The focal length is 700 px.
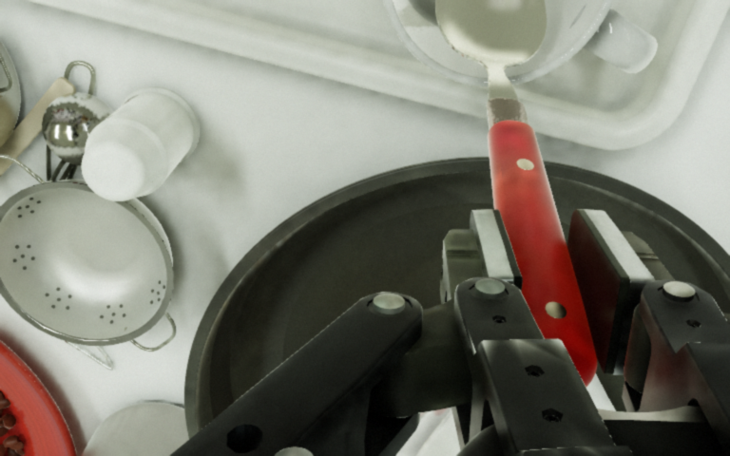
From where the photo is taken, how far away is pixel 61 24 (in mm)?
349

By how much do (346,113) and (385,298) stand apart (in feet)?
0.831

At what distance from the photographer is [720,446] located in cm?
9.1

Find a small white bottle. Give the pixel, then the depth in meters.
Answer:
(168, 127), 0.333 meters

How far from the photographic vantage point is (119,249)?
394mm

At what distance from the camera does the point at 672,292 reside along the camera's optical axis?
0.122 meters

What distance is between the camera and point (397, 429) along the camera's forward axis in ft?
0.400

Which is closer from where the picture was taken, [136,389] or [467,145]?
[467,145]

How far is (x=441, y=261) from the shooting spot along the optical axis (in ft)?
1.287

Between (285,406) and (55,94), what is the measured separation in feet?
1.026

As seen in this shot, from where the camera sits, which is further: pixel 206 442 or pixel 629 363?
pixel 629 363

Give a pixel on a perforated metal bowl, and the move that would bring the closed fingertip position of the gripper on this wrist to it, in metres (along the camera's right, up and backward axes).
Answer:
[111, 266], offset (-0.185, -0.017, -0.229)

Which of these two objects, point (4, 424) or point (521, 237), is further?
point (4, 424)

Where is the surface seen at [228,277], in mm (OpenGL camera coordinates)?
(-66, -24, -340)

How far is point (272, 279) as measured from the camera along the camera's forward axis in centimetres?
39.4

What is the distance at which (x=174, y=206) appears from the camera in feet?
1.280

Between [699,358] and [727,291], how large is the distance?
28.5 cm

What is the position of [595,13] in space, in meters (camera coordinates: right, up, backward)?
(0.080, 0.074, -0.243)

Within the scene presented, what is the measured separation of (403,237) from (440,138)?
0.059 meters
